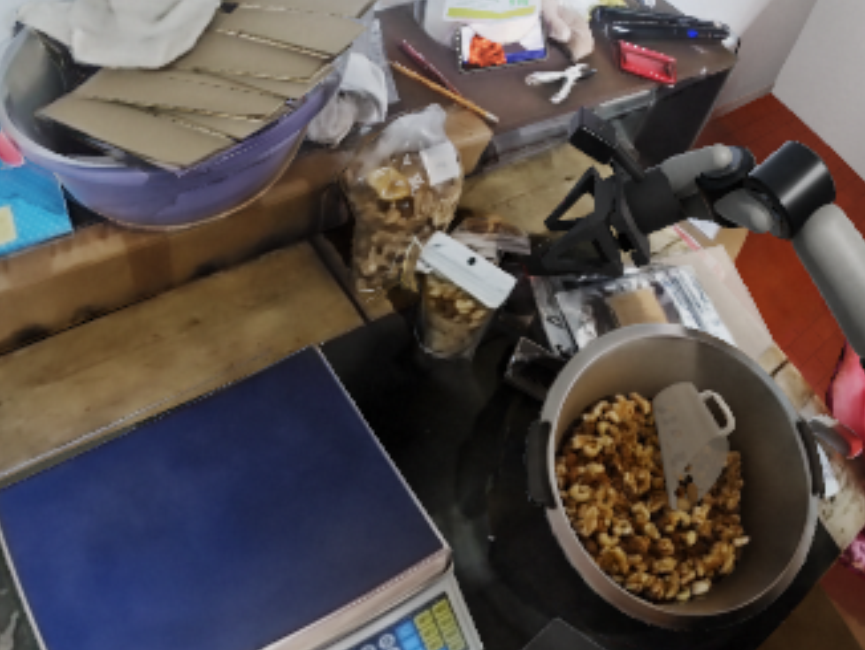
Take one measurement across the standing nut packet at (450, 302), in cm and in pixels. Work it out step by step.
Actual size ≈ 9.5 cm
Endpoints: (414, 280), (490, 326)
Size in the image = √((490 - 414)² + (326 - 280)²) = 89 px
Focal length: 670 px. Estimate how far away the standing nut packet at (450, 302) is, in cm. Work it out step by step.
Depth = focal length · actual size / size in the image = 670 · 9.5 / 89 = 71.5 cm
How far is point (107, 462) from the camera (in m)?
0.529
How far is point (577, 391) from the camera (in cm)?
60.3
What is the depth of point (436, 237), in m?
0.668
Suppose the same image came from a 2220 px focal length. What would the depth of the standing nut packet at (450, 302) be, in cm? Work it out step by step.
Depth = focal length · actual size / size in the image = 2220 · 9.5 / 89 = 237.0 cm
